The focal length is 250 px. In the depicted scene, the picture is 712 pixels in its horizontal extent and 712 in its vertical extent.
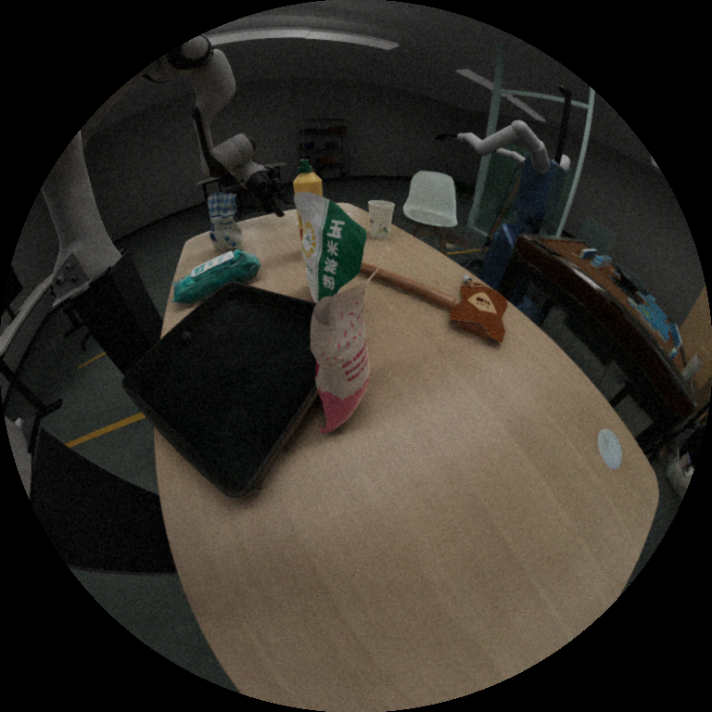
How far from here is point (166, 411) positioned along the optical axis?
26.5cm

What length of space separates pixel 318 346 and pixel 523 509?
0.951 feet

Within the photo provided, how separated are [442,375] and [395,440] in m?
0.121

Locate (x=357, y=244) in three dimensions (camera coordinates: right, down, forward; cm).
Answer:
(0.2, -14.8, 30.3)

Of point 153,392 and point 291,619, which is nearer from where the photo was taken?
point 291,619

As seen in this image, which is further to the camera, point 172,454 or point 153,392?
point 153,392

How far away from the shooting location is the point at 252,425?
10.49 inches

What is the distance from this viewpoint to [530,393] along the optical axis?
0.307 m

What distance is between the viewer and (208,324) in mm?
380

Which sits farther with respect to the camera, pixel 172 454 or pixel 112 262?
pixel 112 262

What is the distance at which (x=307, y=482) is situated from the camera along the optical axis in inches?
9.08

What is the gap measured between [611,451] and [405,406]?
37.6 centimetres

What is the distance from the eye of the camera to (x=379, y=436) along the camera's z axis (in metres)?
0.269

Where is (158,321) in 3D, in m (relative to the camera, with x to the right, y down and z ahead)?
(-0.557, -0.098, 0.536)

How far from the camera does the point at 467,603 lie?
137 mm

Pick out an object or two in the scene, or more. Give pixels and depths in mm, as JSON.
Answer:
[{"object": "brown sauce pouch", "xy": [480, 306], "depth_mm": 413}, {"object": "black tray", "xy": [192, 382], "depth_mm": 302}, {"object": "wooden rolling pin", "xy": [390, 277], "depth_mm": 457}, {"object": "white paper cup", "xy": [383, 225], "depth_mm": 609}, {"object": "teal wet wipes pack", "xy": [237, 260], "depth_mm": 443}]

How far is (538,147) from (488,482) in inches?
54.79

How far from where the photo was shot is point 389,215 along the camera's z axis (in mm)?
590
